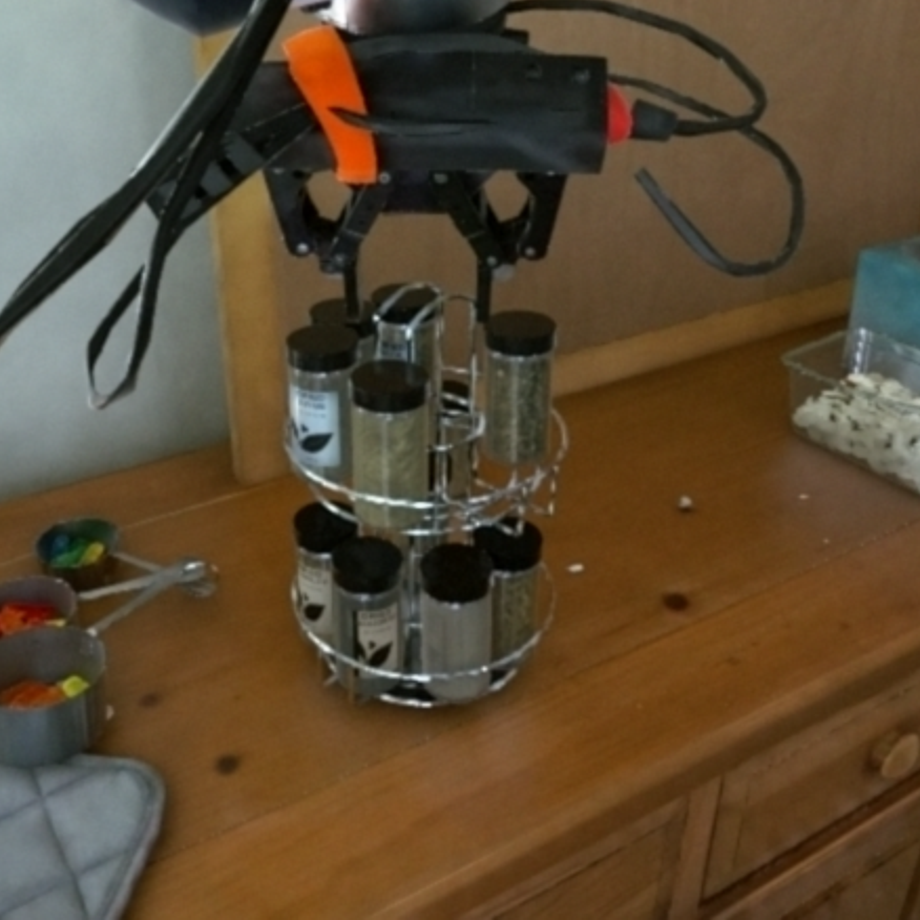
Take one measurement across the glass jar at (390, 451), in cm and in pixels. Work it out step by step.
Physical span ≈ 4.2 cm
Opposite edges: (353, 451), (428, 451)
Apparent span = 428 − 353 = 75 px
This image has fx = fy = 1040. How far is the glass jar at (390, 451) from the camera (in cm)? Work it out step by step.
Depth = focal length × physical span / apparent span = 1040 × 4.2 / 75 = 58.2 cm
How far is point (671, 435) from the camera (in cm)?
97.1
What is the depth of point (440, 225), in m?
0.91
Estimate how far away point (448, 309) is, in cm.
94.4
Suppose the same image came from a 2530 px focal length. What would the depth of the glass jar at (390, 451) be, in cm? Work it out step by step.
Depth = focal length × physical span / apparent span = 2530 × 4.2 / 75 = 141.7 cm
